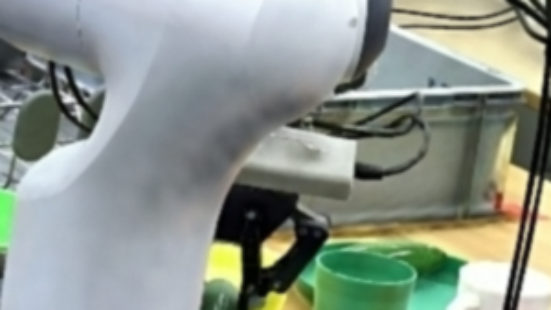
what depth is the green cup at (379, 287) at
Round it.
8ft.
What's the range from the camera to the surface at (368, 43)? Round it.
7ft.
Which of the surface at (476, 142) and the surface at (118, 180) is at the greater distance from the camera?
The surface at (476, 142).
